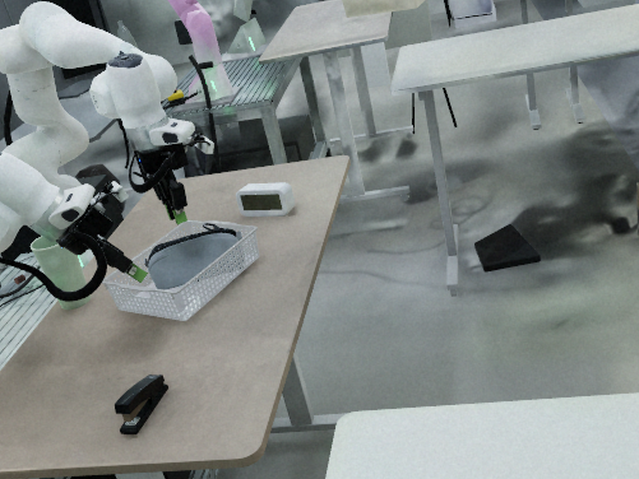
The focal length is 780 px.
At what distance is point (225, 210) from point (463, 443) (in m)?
1.10

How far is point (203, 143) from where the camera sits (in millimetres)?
1629

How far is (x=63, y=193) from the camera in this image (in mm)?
1405

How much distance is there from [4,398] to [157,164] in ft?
1.75

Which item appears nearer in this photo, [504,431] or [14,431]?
[504,431]

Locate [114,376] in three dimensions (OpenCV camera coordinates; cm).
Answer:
(-37.8, 25.2, 143.1)

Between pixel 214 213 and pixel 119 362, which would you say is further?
pixel 214 213

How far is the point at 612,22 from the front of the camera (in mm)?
2846

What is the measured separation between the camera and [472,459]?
1.05 meters

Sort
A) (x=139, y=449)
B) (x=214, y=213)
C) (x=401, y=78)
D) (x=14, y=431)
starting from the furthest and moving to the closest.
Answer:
(x=401, y=78) > (x=214, y=213) > (x=14, y=431) > (x=139, y=449)

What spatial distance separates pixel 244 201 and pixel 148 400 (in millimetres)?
726

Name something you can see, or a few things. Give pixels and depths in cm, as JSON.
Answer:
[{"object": "black stapler", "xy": [135, 398], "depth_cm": 126.7}, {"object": "white rounded box", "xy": [255, 198], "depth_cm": 191.8}]

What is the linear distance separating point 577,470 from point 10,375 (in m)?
1.07

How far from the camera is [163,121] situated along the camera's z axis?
61.47 inches

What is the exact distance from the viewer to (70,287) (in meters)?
1.68

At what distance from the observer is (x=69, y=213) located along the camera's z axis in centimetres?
136.6

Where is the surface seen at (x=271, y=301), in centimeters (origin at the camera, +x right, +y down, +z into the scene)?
(-9.7, 12.3, 155.5)

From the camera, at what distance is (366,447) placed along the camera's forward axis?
43.79 inches
